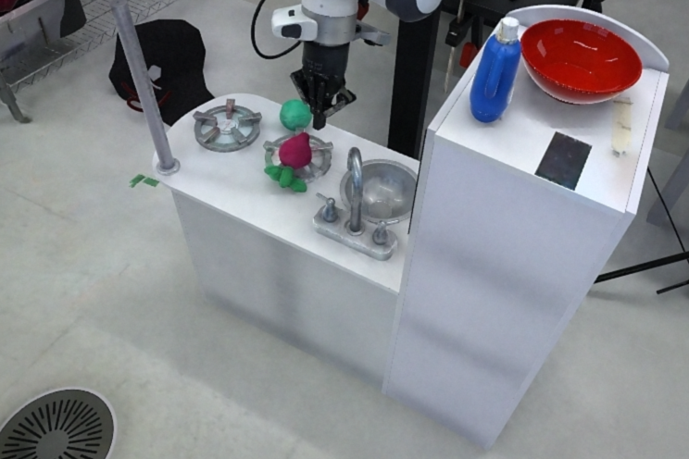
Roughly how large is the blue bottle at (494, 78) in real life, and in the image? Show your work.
Real span ≈ 10.3 cm
Edge pixels: (483, 123), (503, 43)
Span in the image = √((503 - 483)² + (123 - 43)²) = 82 px
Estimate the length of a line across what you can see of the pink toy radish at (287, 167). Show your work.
Real span ≈ 9.7 cm
Edge pixels: (284, 187), (292, 137)
Span in the image = √((292 - 284)² + (187 - 137)²) = 51 px
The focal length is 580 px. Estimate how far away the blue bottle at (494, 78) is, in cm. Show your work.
Distance = focal length · real span / span in the image = 580 · 10.3 / 82 = 72.9 cm
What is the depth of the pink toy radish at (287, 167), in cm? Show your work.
Distance = focal length · real span / span in the image = 580 · 9.7 / 51 = 110.3 cm
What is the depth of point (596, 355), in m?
1.402
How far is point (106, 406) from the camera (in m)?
1.215
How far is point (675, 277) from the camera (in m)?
1.587
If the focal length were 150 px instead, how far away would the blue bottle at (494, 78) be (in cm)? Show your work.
Distance = focal length · real span / span in the image = 150 · 10.3 / 82 = 18.8 cm
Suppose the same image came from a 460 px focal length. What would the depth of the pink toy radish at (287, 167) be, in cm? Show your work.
Distance = focal length · real span / span in the image = 460 · 9.7 / 51 = 87.5 cm
